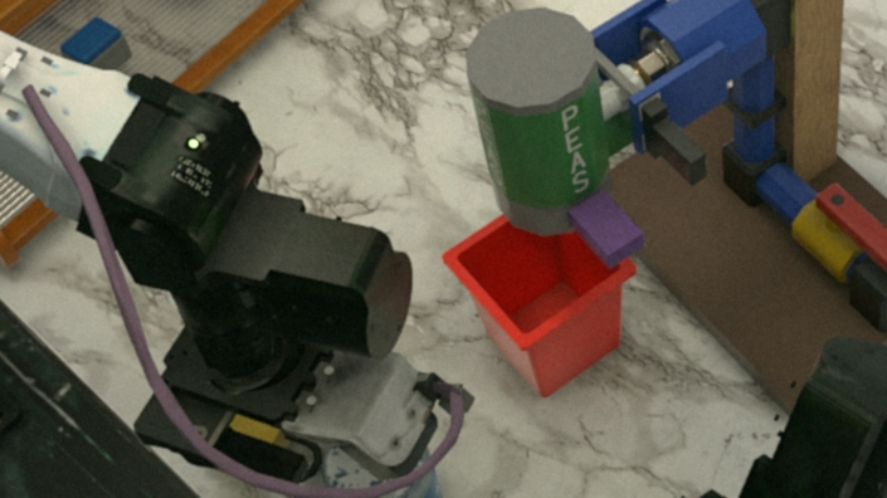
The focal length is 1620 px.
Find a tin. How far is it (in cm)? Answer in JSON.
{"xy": [525, 69], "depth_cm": 87.9}
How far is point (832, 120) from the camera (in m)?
1.092
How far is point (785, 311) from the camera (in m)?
1.060
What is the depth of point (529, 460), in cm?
102.9
